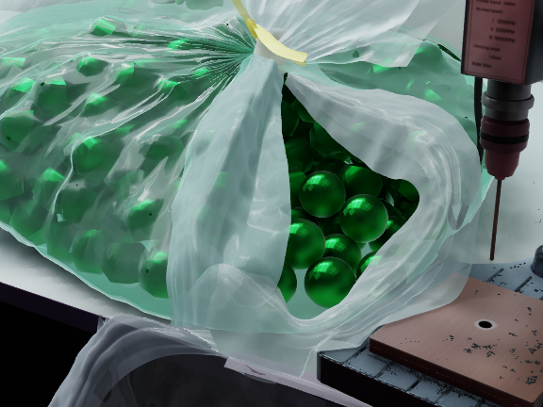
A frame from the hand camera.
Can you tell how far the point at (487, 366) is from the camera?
50.1 centimeters

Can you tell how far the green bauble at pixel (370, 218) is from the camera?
65.1 centimeters

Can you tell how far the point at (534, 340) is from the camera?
52.6 centimeters

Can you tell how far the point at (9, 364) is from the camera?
175.4 centimeters

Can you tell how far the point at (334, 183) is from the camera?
68.5 centimeters

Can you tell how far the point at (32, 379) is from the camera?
170.4 centimeters

